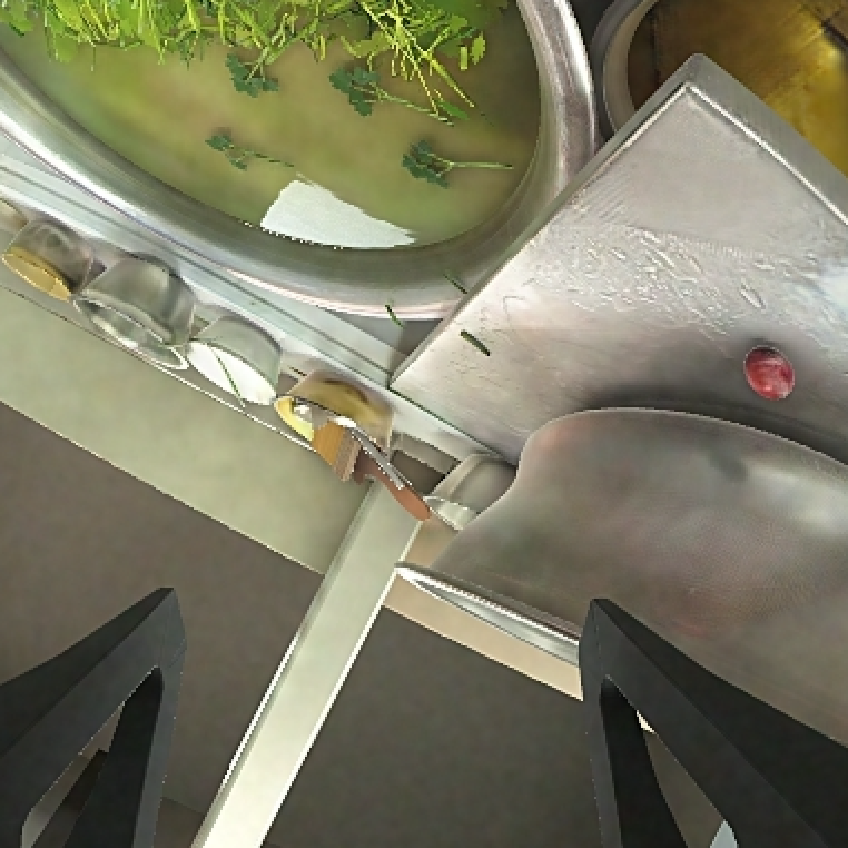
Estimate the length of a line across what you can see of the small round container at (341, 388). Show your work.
True span ≈ 14.9 cm
Edges: (280, 395), (393, 424)
Apparent span = √((393 - 280)² + (424 - 395)²) = 117 px
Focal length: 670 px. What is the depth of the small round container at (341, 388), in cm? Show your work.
Distance = focal length · true span / apparent span = 670 · 14.9 / 117 = 85.3 cm
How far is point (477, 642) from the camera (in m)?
0.979
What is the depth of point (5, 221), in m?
0.811
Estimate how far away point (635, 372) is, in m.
0.435
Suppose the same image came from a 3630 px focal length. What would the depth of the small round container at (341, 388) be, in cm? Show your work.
Distance = focal length · true span / apparent span = 3630 · 14.9 / 117 = 462.3 cm
